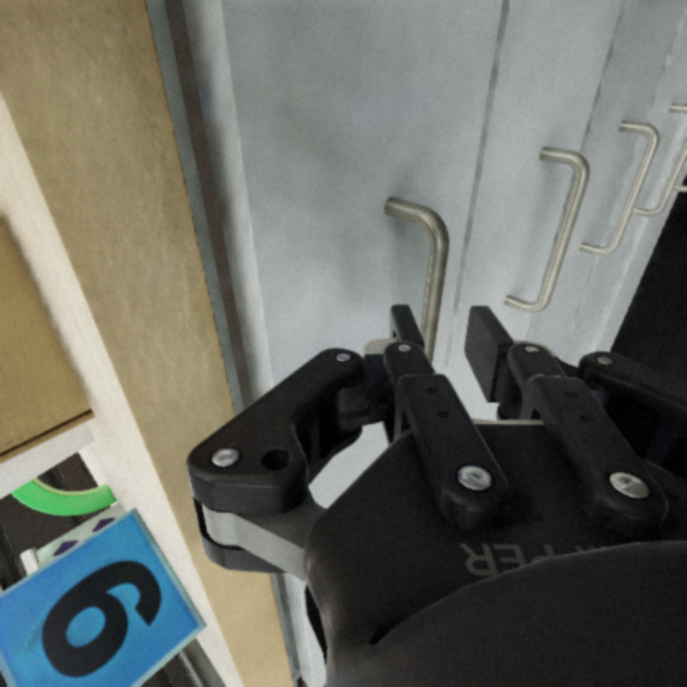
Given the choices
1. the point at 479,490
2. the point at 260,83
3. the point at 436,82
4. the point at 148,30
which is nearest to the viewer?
the point at 479,490

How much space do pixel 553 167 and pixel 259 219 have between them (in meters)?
0.233

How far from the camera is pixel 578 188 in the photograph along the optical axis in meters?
0.250

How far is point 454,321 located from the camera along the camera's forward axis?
270mm

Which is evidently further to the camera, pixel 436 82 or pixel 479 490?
pixel 436 82

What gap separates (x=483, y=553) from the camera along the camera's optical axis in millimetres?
67

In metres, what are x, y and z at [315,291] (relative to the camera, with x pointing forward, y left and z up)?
(0.167, 0.011, 0.020)

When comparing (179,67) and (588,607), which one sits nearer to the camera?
(588,607)

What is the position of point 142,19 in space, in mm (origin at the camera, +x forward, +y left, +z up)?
(90, 43, 69)

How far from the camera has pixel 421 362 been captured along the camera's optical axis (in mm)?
117

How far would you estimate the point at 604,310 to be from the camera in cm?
61.7

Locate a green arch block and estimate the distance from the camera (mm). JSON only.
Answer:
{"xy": [98, 499], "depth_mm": 426}

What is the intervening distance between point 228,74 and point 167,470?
123mm

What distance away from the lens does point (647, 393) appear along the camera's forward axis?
0.350ft

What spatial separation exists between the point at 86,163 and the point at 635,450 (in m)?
0.158

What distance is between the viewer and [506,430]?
9.5 cm

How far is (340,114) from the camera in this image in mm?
140

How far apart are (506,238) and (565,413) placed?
208mm
